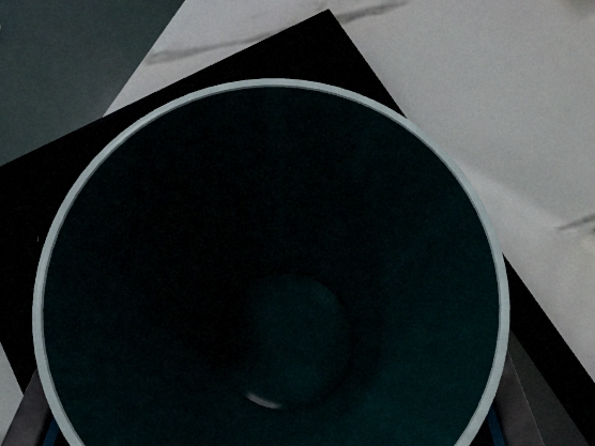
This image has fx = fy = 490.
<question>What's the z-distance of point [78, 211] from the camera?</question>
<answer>about 9.2 centimetres</answer>
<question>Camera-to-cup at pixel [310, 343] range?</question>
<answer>about 20.1 centimetres</answer>
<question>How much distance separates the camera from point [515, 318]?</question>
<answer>about 24.1 centimetres</answer>
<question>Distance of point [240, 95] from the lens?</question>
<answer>about 9.8 centimetres</answer>
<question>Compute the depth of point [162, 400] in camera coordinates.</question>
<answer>about 12.2 centimetres</answer>
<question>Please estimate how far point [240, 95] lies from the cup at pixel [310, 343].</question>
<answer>about 12.9 centimetres</answer>
